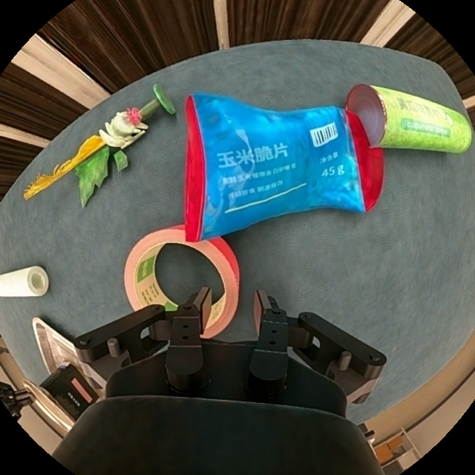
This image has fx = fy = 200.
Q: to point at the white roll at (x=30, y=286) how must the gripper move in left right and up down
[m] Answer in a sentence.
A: The lateral and vertical move bringing the gripper in line with the white roll at (x=30, y=286) is 0.285 m to the left and 0.018 m down.
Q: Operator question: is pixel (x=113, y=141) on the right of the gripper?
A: No
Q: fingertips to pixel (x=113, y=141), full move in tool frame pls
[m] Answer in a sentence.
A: Move 0.121 m to the left, 0.146 m up and 0.021 m forward.
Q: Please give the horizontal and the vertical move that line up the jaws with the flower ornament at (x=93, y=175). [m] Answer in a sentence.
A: The end effector points straight at the flower ornament after shifting 0.157 m to the left and 0.117 m up.
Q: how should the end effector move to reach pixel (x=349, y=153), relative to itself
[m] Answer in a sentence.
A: For the jaws to reach pixel (x=349, y=153), they need to travel 0.106 m to the right, 0.127 m up and 0.015 m forward.
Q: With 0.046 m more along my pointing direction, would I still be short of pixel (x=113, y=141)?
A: No
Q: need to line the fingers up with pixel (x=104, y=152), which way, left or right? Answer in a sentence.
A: In the photo, pixel (x=104, y=152) is found to the left of the gripper.
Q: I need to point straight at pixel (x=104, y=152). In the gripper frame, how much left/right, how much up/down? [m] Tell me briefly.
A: It's 0.139 m to the left and 0.139 m up.
